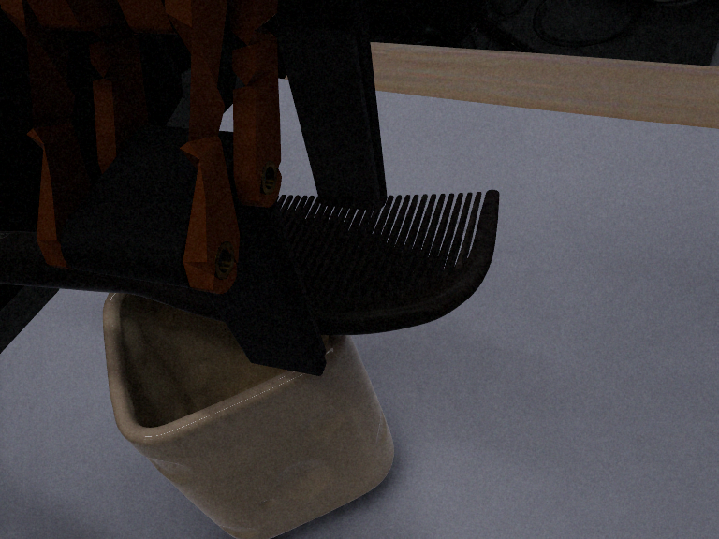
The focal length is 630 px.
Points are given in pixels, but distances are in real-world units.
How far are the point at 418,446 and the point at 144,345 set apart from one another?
132 mm

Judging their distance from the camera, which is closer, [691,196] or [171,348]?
[171,348]

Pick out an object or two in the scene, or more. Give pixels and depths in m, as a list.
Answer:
- black comb [381,288]: 0.165 m

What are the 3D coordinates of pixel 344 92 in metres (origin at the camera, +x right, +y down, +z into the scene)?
(-0.004, -0.047, 0.169)

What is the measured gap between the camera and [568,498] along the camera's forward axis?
0.880ft

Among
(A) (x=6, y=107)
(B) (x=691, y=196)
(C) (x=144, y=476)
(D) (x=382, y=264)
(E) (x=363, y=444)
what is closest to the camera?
(D) (x=382, y=264)

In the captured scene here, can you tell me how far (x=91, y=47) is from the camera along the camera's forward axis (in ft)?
0.354

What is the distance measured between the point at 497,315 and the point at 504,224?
6.7 centimetres

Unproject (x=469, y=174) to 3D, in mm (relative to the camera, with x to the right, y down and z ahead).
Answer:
(71, -62, 412)

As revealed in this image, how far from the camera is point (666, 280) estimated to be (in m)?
0.328

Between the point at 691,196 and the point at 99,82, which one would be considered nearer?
the point at 99,82

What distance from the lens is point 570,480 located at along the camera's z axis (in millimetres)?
273

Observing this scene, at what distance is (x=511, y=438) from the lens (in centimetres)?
29.1

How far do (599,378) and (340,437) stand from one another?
138 millimetres

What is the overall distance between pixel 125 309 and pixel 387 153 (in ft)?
0.790

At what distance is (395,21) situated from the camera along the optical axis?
5.393ft

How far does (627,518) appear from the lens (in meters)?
0.258

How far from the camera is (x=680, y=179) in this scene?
1.219ft
